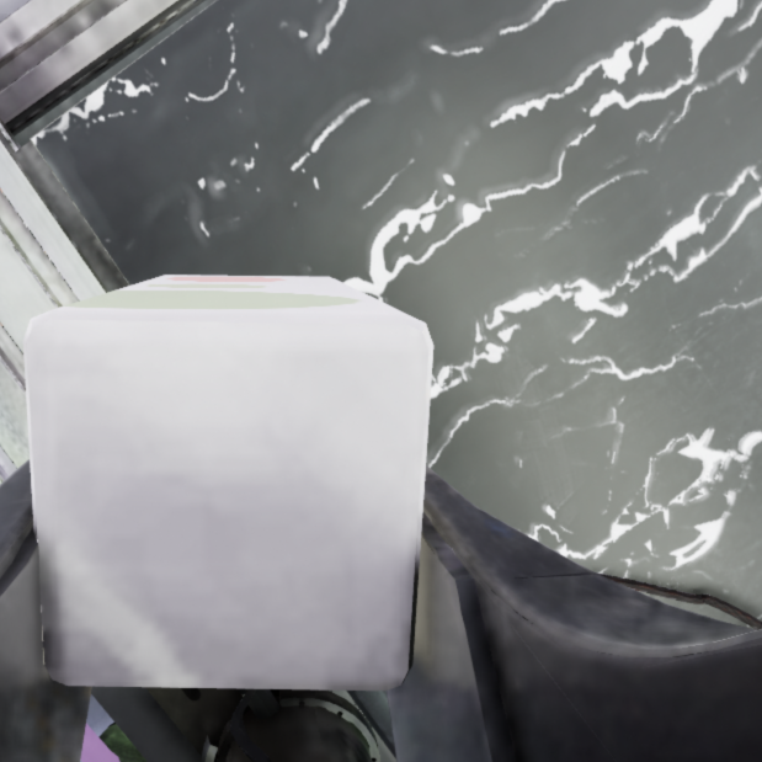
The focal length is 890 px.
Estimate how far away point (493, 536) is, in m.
0.099
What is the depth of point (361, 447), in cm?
9.5
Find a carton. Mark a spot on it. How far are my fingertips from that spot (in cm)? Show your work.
Where the fingertips would meet: pixel (236, 422), depth ~ 14.1 cm
Carton: pixel (266, 451), depth ~ 9.5 cm
Ahead = object depth - fingertip depth = 9.5 - 14.1 = -4.6 cm
Right of the fingertips ~ 0.4 cm
Down from the fingertips ~ 0.7 cm
Distance = sqrt(ahead**2 + right**2 + down**2) = sqrt((-4.6)**2 + 0.4**2 + 0.7**2) = 4.7 cm
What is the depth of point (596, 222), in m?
0.325
